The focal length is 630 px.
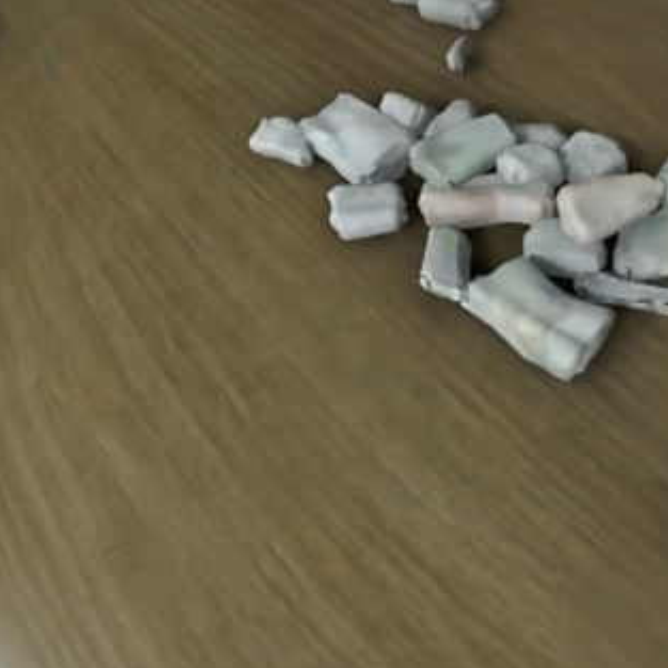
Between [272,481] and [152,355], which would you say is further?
[152,355]

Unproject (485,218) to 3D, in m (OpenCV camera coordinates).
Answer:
(0.037, -0.028, 0.149)

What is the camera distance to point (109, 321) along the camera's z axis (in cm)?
17.8

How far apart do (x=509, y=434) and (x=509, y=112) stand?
94mm

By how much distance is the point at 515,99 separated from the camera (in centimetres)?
16.9

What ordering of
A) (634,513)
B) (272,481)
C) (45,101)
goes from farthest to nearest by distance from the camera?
(45,101) → (272,481) → (634,513)

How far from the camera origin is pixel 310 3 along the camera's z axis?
21.9cm

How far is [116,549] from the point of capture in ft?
0.484

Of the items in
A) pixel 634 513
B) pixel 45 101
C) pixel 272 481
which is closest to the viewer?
pixel 634 513

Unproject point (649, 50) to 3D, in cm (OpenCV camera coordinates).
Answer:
(9.6, -8.9, 16.3)

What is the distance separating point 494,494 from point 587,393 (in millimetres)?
30

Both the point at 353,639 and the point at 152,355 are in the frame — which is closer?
the point at 353,639

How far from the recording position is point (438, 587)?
0.122 meters

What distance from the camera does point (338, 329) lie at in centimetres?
15.4

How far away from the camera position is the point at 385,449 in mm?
138

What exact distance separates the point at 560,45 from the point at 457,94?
39 mm

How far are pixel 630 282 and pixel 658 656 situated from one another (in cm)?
8.3

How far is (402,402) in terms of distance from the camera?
141 millimetres

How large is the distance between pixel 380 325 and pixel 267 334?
0.030 meters

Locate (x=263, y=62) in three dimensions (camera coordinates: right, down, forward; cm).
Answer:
(-2.8, -9.5, 20.9)

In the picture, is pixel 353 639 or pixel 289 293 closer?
pixel 353 639

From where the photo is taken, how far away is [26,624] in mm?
146
